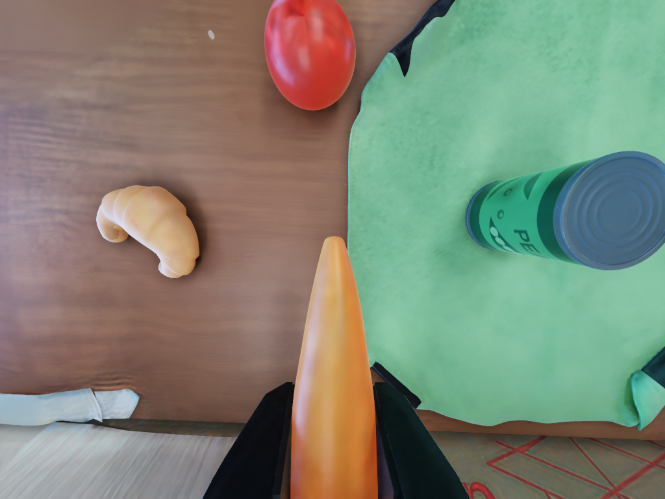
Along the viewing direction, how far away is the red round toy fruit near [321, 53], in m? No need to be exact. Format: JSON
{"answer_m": 0.09}
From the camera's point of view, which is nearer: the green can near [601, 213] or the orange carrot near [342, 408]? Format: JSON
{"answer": "orange carrot"}
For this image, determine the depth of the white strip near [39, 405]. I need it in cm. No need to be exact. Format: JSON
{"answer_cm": 16}
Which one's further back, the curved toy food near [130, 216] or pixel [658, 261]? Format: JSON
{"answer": "pixel [658, 261]"}
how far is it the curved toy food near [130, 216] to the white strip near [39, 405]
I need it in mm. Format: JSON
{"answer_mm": 171}
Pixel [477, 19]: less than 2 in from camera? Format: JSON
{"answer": false}
